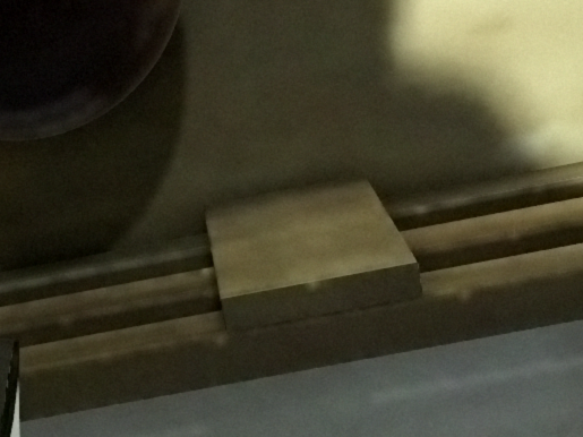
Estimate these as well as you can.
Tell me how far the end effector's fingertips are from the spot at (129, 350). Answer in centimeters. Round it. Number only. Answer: 5
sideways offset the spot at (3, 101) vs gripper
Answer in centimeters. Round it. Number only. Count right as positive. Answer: -5
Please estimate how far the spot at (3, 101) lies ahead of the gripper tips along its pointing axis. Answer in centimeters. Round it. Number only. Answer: 4
